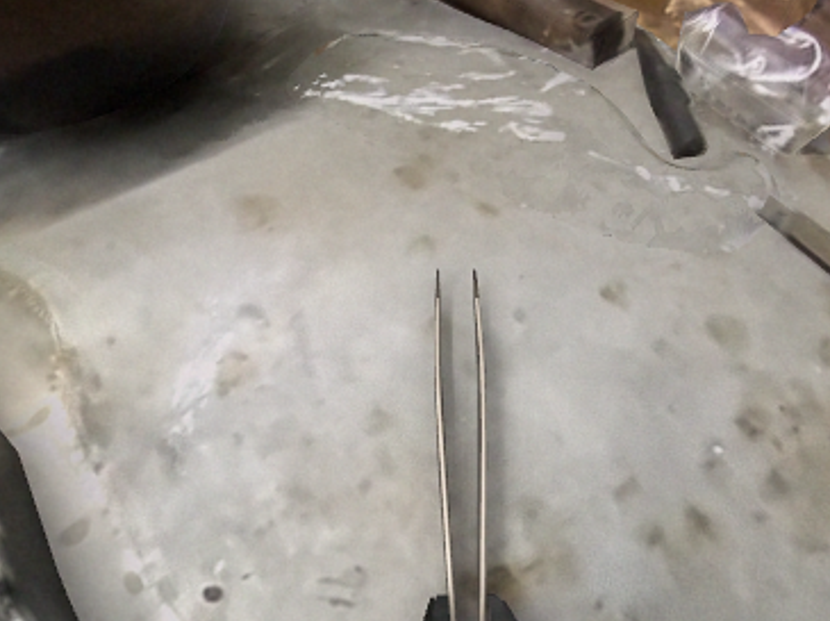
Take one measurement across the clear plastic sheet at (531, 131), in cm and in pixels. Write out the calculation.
Actual size: about 19.0 cm
Opposite edges: (327, 43), (759, 230)
Size in the image = sqrt((759 - 327)^2 + (230 - 43)^2) = 471 px
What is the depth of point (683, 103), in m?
0.230
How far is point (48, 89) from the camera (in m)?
0.202
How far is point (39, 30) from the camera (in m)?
0.175
